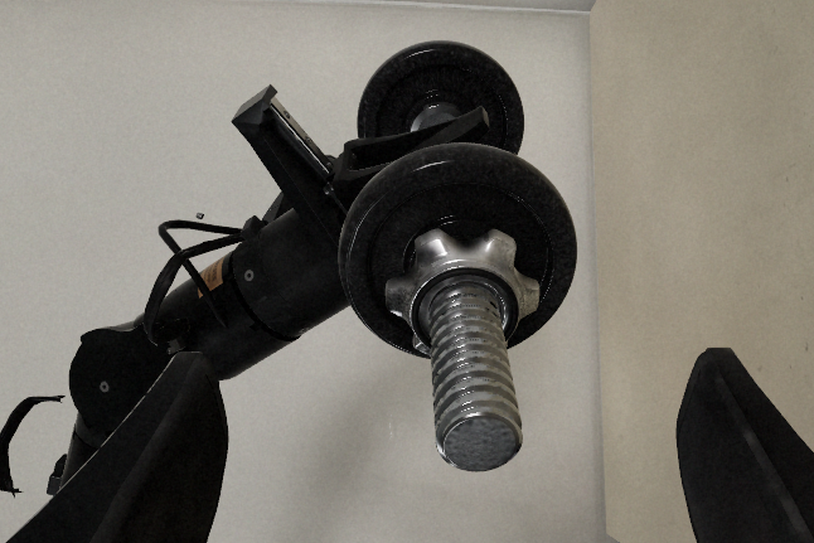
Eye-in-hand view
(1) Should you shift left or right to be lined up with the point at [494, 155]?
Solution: right
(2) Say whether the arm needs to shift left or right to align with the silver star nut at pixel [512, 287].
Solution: right
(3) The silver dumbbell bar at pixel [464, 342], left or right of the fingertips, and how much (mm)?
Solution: 2 mm right
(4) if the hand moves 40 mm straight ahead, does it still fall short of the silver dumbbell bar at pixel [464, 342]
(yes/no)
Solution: yes
